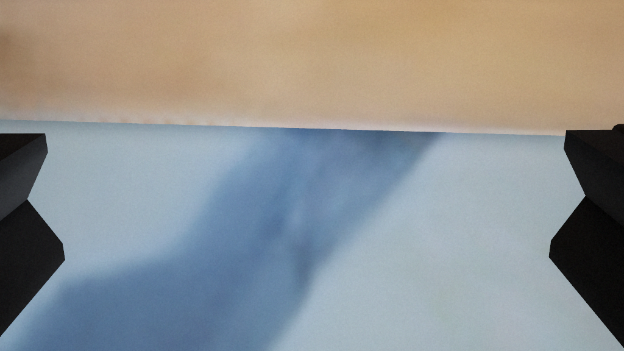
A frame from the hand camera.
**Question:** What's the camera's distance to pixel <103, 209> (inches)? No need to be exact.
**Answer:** Roughly 9 in.

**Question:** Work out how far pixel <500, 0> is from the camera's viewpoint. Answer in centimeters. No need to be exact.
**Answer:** Its depth is about 20 cm.

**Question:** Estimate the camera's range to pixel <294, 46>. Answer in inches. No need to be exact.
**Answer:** That's 8 in.

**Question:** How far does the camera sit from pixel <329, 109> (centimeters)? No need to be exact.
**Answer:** Somewhere near 20 cm.

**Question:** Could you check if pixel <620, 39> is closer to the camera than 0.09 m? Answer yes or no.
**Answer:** no

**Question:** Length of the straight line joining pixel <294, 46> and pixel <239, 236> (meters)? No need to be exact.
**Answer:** approx 0.08 m

